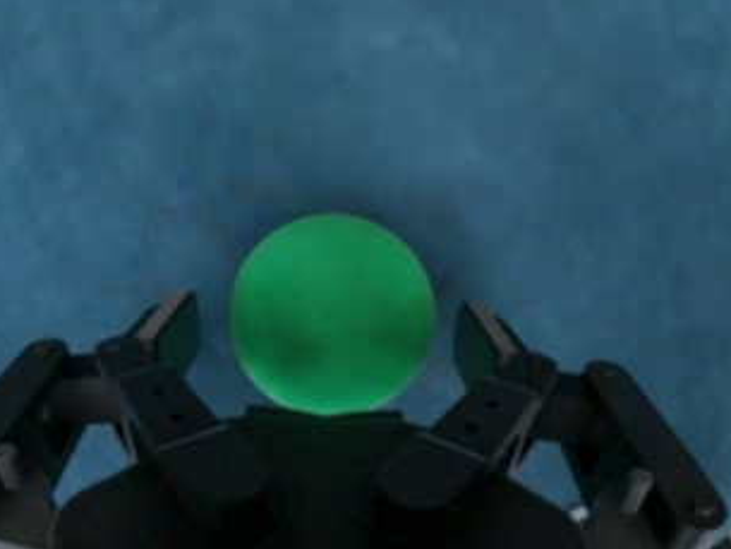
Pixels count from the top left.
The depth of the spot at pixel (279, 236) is 128 mm.
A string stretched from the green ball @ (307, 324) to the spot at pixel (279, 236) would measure 30 mm.
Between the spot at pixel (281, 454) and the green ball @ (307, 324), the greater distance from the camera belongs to the green ball @ (307, 324).
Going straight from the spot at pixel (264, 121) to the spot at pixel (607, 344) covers 179 mm.
